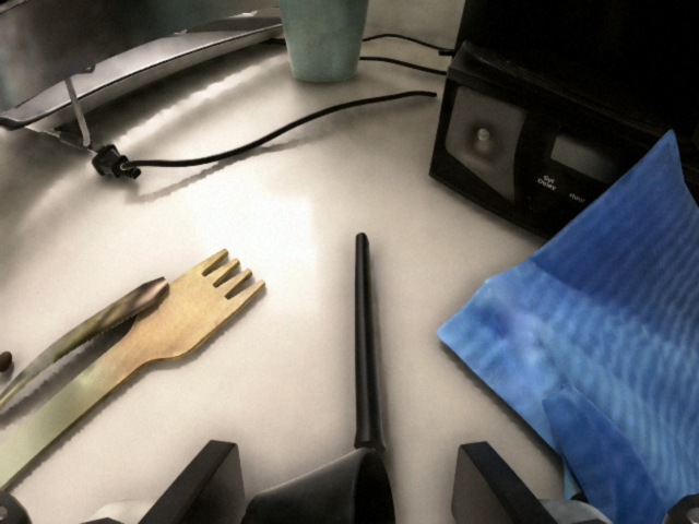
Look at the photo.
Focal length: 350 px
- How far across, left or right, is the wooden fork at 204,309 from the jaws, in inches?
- The side offset from the fingertips to the wooden fork at 204,309 works out to 1.9 inches to the left.
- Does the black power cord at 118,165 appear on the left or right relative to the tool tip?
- To line up with the black power cord at 118,165, the gripper must shift left.
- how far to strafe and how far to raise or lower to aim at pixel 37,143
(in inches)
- Before approaching pixel 37,143, the arm must first move 11.5 inches to the left and 6.7 inches up.
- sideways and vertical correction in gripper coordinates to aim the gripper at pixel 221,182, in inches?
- To center pixel 221,182 on the tool axis, the gripper moves 2.5 inches to the left and 3.8 inches up.
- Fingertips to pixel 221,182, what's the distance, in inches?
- Straight-line range from the fingertips to pixel 221,182: 5.6 inches.
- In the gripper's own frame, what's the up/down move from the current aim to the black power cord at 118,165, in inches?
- According to the wrist camera, the black power cord at 118,165 sits relative to the claw's center line at 4.4 inches up.
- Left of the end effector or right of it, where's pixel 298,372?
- To reach pixel 298,372, the hand has to go left.
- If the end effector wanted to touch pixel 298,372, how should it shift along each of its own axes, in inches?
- The hand-frame displacement from the fingertips to pixel 298,372 is 0.6 inches to the left, 0.8 inches up and 0.9 inches forward.
